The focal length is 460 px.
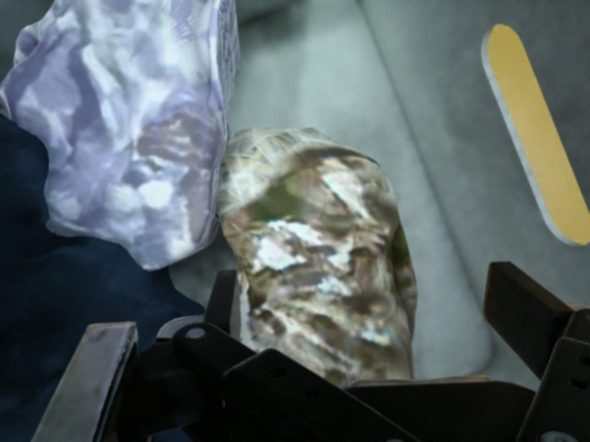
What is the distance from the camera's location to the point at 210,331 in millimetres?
111

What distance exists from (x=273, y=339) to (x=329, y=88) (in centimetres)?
17.2

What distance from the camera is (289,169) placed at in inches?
8.47

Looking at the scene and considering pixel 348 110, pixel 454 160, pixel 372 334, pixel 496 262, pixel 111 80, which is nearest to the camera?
pixel 496 262

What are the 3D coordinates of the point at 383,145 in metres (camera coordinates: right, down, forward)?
(0.058, -0.049, 0.302)

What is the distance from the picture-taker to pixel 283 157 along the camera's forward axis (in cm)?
21.5

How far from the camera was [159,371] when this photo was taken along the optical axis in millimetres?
106

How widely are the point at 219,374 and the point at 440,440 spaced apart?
0.145 feet

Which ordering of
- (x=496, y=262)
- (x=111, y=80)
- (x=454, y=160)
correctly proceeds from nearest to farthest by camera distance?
(x=496, y=262), (x=111, y=80), (x=454, y=160)

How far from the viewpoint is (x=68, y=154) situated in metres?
0.191

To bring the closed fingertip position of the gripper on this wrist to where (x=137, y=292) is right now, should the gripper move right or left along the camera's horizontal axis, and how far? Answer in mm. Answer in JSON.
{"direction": "left", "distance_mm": 88}

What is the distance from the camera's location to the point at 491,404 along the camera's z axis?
0.296 feet

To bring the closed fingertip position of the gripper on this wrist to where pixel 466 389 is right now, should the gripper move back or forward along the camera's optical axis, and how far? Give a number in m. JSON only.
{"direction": "back", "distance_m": 0.078}

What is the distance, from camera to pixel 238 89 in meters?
0.295

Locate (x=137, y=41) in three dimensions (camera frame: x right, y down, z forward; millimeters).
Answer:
(-61, -69, 178)

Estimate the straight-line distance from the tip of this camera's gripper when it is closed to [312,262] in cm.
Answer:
3.8

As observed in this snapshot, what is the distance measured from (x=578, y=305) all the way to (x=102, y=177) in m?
0.171

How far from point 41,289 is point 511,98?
0.979ft

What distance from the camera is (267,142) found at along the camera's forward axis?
0.710 feet

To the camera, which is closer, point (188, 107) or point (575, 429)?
point (575, 429)

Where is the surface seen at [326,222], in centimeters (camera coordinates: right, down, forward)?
(1.5, 0.1, 21.2)

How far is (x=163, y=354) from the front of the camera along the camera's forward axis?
11.2cm

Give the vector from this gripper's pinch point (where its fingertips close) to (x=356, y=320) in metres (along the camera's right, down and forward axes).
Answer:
(0.005, 0.025, 0.037)

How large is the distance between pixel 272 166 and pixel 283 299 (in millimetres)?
62

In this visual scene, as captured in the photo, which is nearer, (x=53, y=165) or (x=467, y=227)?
(x=53, y=165)

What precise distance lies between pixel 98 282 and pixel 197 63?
0.097 m

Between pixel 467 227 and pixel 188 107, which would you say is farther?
pixel 467 227
